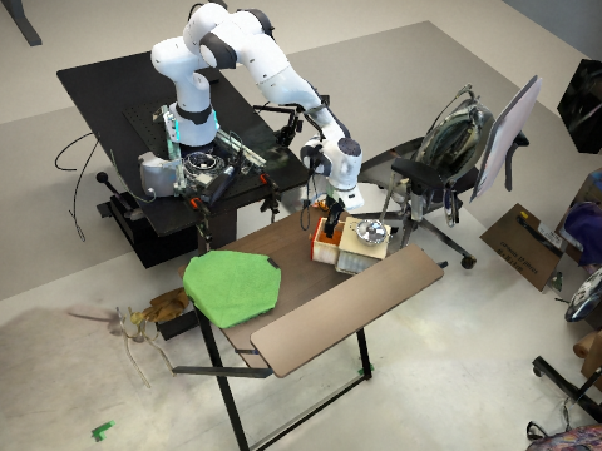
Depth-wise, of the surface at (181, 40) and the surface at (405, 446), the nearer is the surface at (181, 40).
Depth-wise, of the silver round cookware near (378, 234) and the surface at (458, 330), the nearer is the silver round cookware near (378, 234).
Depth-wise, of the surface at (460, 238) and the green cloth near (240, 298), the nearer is the green cloth near (240, 298).
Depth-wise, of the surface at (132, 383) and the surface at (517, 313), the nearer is the surface at (132, 383).
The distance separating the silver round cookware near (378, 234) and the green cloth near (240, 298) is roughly 0.5 meters.
